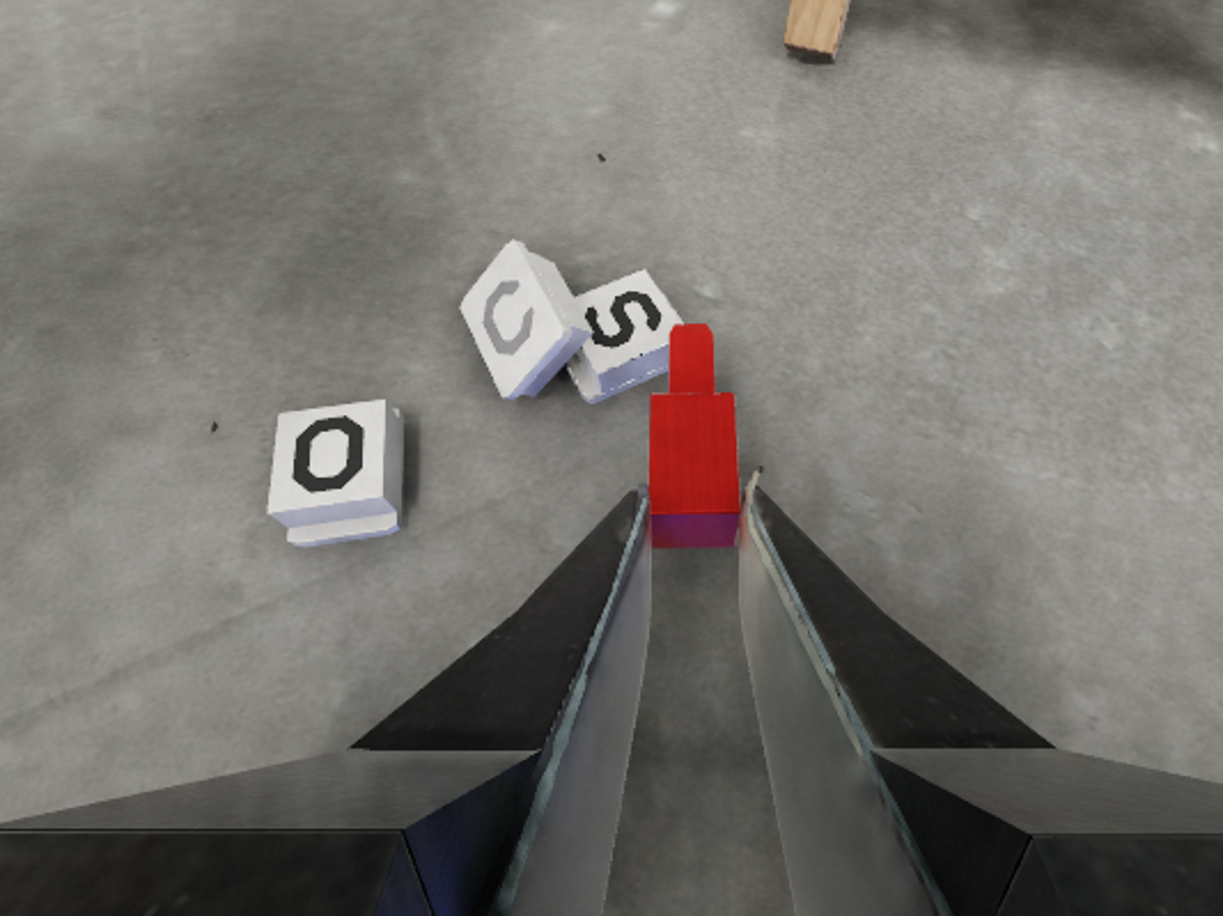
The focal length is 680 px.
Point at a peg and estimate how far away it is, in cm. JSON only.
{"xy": [678, 476], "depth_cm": 10.5}
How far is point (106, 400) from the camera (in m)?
0.157
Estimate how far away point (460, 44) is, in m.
0.220
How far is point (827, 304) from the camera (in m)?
0.173
